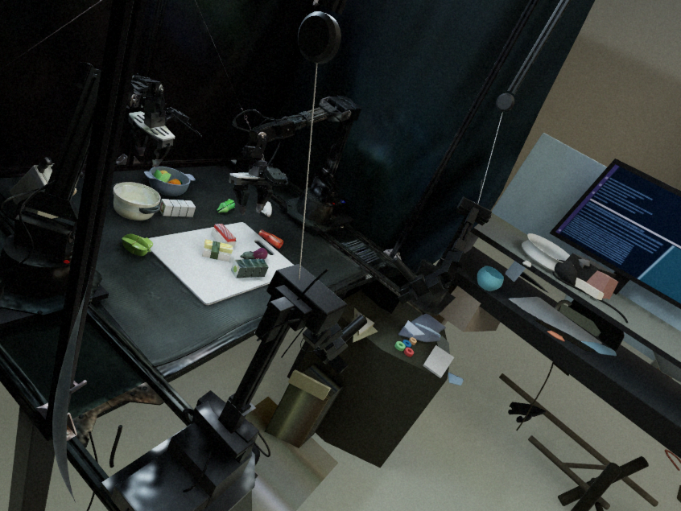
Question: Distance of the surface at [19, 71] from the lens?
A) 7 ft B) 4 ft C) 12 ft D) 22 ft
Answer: B

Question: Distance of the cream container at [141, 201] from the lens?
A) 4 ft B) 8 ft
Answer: A

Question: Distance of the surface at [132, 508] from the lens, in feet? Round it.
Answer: 2 ft

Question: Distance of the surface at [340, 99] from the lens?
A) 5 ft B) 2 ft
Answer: A

